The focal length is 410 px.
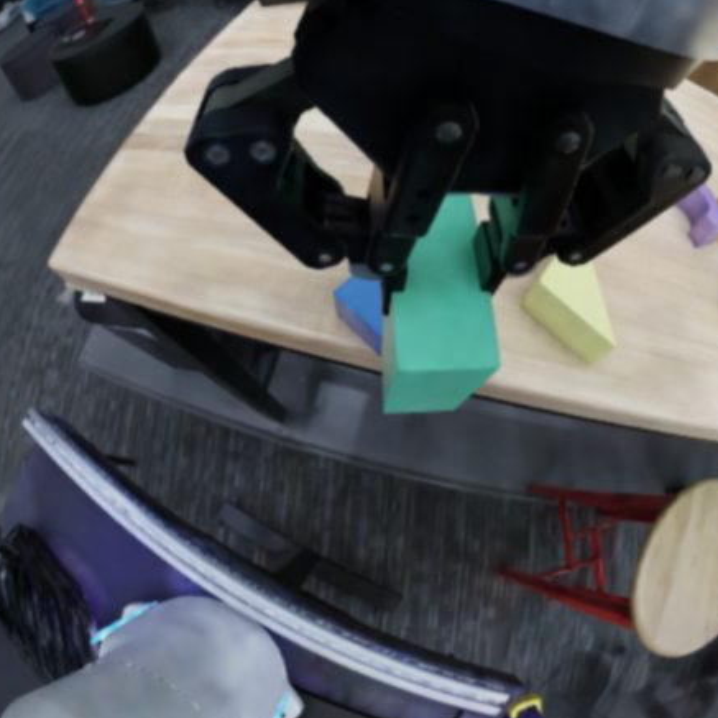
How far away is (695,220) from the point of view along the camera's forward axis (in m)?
0.305

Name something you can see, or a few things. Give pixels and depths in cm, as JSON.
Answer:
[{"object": "stool", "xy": [692, 543], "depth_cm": 49.2}, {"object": "purple notched block", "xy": [699, 211], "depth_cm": 29.8}, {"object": "yellow triangular block", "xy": [554, 299], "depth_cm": 25.5}]

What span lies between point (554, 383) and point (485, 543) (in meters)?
1.057

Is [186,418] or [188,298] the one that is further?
[186,418]

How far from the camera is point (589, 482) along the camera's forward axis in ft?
3.877

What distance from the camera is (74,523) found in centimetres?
34.1

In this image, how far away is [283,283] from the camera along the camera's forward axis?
30.2cm

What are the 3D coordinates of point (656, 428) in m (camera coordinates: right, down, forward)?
(0.255, 0.068, 0.284)

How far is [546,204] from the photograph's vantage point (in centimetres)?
8.4

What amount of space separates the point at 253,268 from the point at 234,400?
3.440 ft

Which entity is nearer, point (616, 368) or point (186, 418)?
point (616, 368)

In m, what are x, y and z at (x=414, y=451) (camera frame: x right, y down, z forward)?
(0.172, 0.286, 1.232)

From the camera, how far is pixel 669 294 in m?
0.293

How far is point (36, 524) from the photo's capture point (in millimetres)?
337

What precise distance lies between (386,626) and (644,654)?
100.2 cm

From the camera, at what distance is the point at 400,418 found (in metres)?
1.263

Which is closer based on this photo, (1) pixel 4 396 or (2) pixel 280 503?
(2) pixel 280 503

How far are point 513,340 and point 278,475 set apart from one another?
1060 mm
